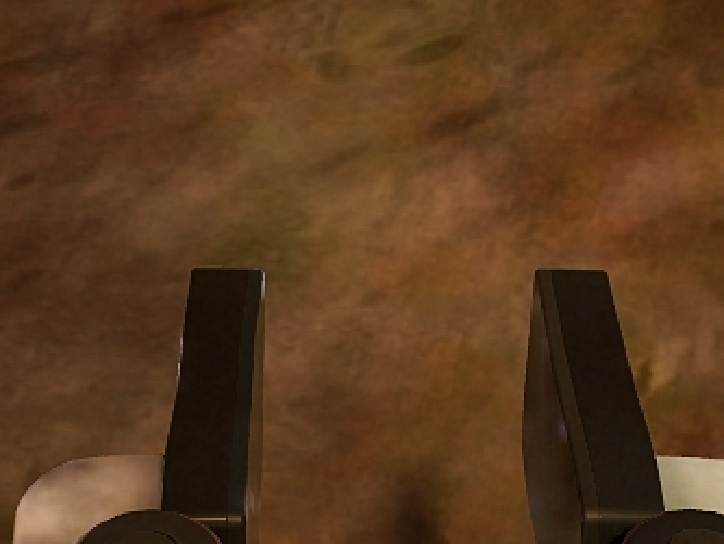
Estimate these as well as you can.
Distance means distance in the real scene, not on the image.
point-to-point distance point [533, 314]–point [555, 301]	7 mm.
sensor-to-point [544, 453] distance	167 mm.
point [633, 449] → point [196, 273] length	45 mm.
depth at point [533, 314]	176 mm.
